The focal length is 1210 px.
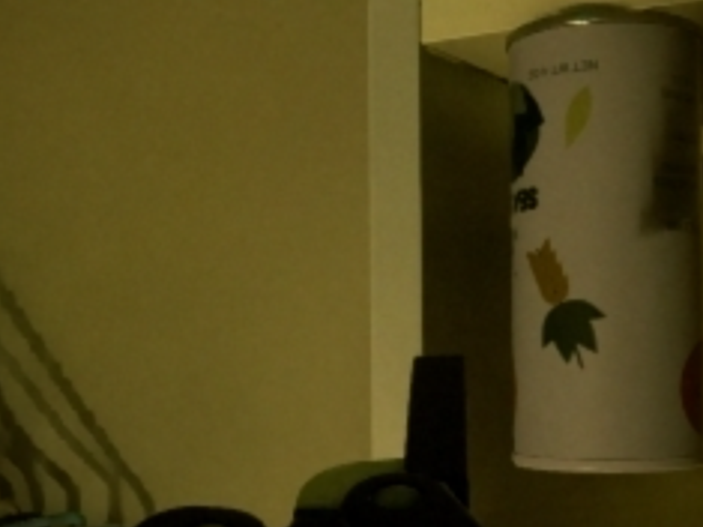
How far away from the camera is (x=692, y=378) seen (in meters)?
0.234

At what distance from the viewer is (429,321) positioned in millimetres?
261

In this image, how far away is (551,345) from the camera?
0.235 m

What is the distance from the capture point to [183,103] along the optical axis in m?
0.833

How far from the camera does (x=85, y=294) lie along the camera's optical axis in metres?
0.877

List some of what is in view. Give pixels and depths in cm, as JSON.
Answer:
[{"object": "shaker can", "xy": [608, 97], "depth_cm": 23.3}]

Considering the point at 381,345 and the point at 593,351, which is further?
the point at 381,345

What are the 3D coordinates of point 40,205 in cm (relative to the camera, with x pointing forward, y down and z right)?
(90.4, -4.2, -22.6)

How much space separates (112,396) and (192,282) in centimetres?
10.7

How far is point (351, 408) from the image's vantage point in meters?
0.751

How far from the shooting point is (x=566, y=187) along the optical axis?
0.235m

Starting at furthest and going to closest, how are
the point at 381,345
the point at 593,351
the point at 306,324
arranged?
the point at 306,324 → the point at 381,345 → the point at 593,351

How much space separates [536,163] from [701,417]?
0.199 ft

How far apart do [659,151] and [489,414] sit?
0.081 m

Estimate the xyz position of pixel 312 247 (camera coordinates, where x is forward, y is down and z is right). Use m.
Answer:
(0.771, -0.010, -0.024)

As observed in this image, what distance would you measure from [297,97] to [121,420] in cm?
26.0

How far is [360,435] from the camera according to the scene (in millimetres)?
747
